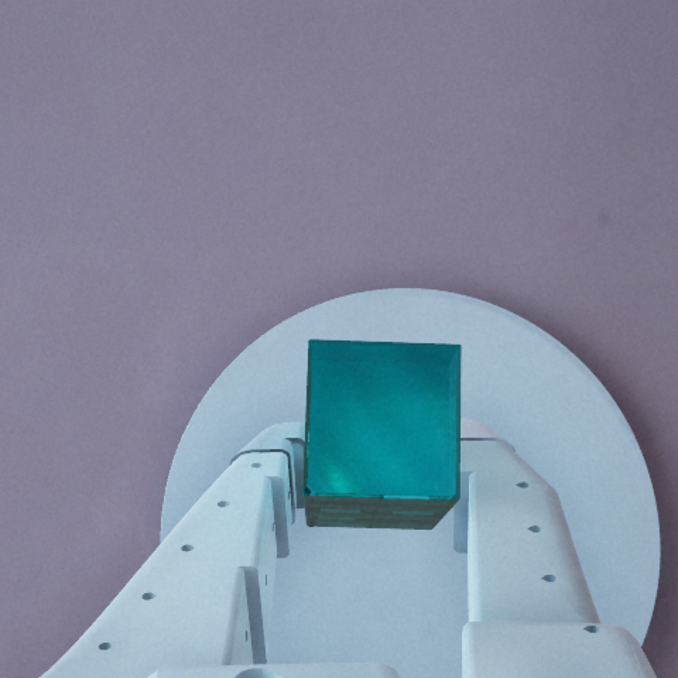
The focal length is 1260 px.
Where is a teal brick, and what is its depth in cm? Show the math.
Position in the image: (367, 462)
Endpoints: (305, 432), (460, 437)
Apparent size = √((460 − 305)² + (437 − 432)²) = 155 px
Actual size ≈ 1.9 cm
Depth = focal length × actual size ÷ apparent size = 1260 × 1.9 ÷ 155 = 15.4 cm
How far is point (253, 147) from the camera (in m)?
0.242
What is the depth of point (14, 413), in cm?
22.2
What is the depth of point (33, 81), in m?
0.240
